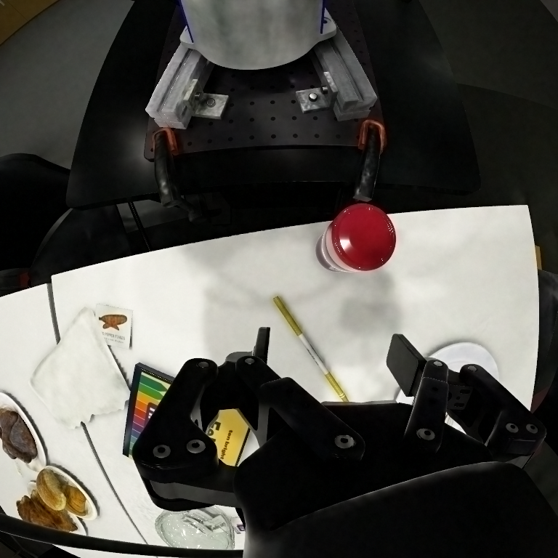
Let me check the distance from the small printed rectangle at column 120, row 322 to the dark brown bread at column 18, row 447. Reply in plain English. My estimate is 42.1 centimeters.
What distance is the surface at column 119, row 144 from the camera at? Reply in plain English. 30.7 centimeters, roughly.
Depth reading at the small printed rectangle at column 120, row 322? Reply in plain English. I'd say 31.5 centimeters.
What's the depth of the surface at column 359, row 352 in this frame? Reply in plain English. About 31.4 centimeters from the camera.
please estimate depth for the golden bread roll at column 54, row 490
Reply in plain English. I'd say 28.3 centimeters.
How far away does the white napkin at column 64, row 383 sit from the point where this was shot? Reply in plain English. Somewhere near 31.5 centimeters.
